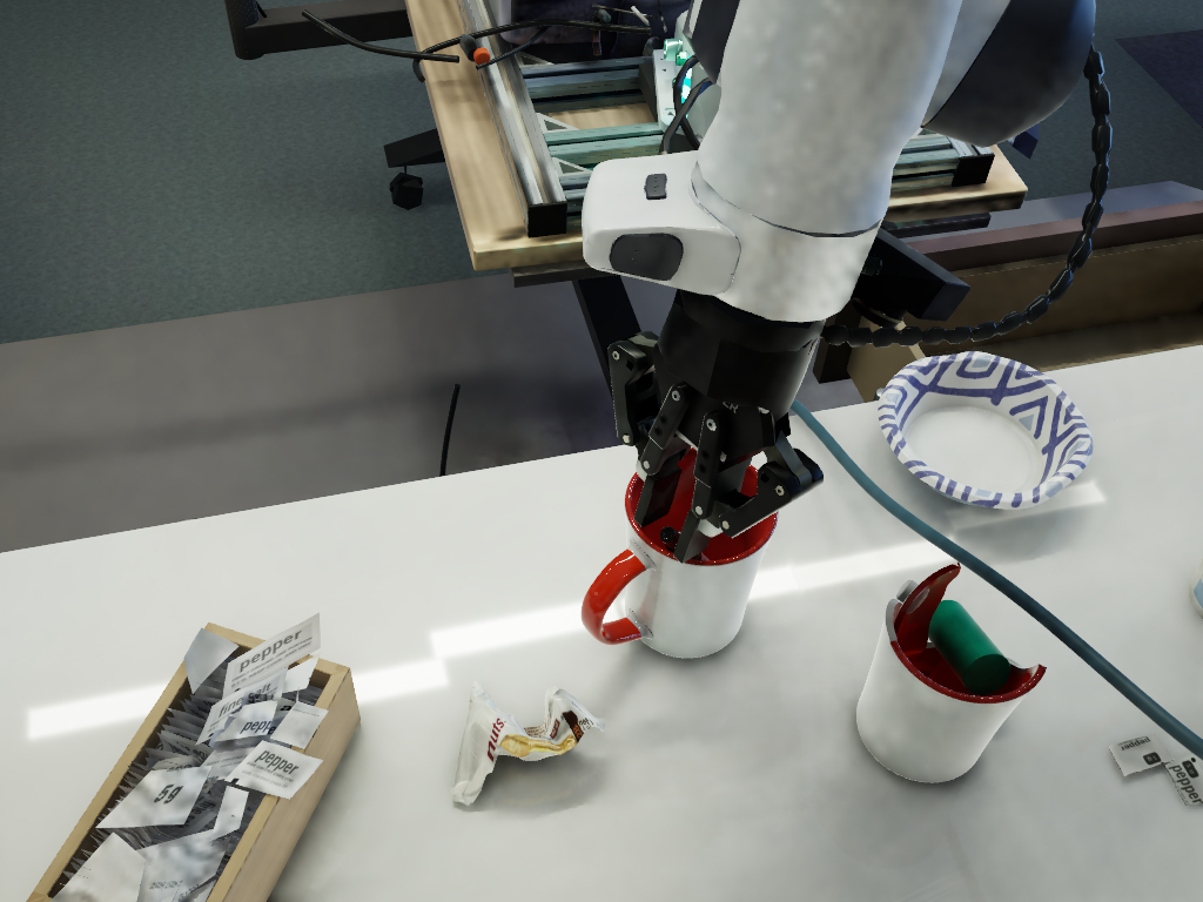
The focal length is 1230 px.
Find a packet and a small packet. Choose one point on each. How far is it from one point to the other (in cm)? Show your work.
Packet: pixel (308, 639), depth ≈ 70.3 cm
Small packet: pixel (1190, 786), depth ≈ 73.5 cm
Offset across the image ≈ 52.9 cm
Depth offset = 73.5 − 70.3 = 3.2 cm
Distance = √(offset across the image² + depth offset²) = √(52.9² + 3.2²) = 53.0 cm
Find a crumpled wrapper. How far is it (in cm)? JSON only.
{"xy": [499, 735], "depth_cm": 69.5}
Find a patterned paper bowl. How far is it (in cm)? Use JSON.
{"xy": [935, 422], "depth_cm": 92.3}
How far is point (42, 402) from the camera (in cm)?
205.3
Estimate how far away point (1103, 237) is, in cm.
118.0
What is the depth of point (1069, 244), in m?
1.175
